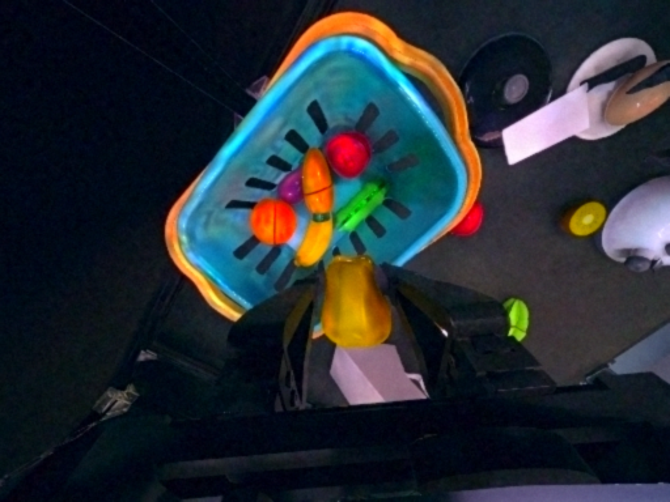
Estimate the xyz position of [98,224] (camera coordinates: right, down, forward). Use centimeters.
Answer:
(-18.4, -2.1, 16.5)

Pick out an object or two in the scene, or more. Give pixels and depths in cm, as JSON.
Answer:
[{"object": "black toy pot lid", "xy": [491, 84], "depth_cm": 24.6}, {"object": "orange carrot", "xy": [317, 200], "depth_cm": 24.6}, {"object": "yellow food", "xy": [317, 235], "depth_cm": 28.6}, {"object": "green vegetable", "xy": [348, 224], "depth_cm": 29.1}, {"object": "toy cleaver", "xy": [562, 118], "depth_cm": 25.9}, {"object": "bell pepper", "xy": [351, 297], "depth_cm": 13.4}]

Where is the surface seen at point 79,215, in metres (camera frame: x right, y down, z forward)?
(-0.177, -0.025, 0.147)

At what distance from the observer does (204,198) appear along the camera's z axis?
0.18 meters

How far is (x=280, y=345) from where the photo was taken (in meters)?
0.07

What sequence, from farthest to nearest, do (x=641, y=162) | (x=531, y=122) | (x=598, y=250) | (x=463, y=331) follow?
(x=598, y=250)
(x=641, y=162)
(x=531, y=122)
(x=463, y=331)

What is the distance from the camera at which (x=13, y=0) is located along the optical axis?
77 millimetres

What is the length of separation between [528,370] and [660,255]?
0.42 meters

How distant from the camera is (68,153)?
0.12m

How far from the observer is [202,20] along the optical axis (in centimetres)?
14.1

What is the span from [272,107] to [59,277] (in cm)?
20.9

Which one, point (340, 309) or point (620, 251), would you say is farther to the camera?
point (620, 251)

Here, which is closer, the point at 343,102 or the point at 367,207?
the point at 343,102

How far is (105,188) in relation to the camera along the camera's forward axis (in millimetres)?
152

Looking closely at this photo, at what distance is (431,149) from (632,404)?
0.18m

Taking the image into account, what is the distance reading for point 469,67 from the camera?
0.24 meters

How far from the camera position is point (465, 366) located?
0.221 ft

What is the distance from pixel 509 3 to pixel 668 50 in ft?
0.67
